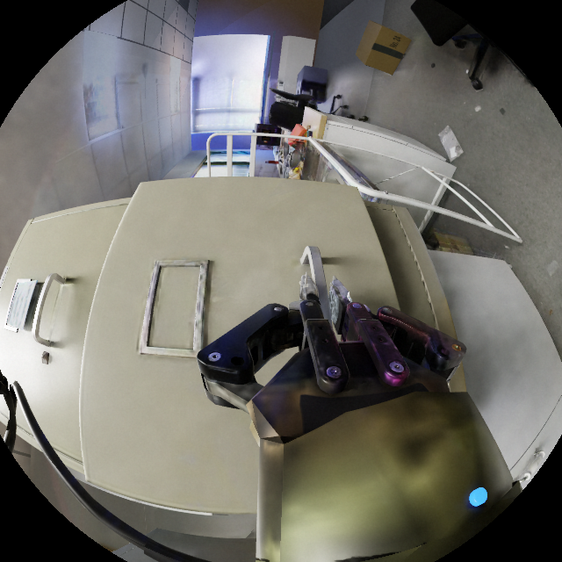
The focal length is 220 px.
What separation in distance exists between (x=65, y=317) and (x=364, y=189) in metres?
0.562

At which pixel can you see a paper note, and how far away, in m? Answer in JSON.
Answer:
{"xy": [31, 290], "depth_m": 0.169}

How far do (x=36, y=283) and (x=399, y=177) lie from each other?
1423mm

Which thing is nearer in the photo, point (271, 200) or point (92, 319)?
point (92, 319)

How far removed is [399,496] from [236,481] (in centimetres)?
15.3

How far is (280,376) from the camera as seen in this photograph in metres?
0.078

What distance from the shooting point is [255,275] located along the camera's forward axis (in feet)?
0.635

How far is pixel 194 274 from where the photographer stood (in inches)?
7.32

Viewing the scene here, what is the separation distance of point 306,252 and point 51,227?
0.433 meters

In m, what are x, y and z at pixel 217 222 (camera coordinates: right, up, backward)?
(-0.066, 0.060, -0.217)

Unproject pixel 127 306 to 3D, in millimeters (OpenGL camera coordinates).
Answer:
(-136, -23, -162)

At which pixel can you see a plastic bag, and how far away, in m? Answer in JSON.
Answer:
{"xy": [448, 136], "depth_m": 0.899}

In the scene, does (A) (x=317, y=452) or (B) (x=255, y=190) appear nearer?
(A) (x=317, y=452)

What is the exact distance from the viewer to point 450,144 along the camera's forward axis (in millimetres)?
906

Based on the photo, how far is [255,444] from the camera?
128 mm

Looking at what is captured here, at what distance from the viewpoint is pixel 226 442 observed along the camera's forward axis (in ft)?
0.415

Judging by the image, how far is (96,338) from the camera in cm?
14.3

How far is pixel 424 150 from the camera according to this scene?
0.861 meters

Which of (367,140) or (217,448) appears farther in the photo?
(367,140)
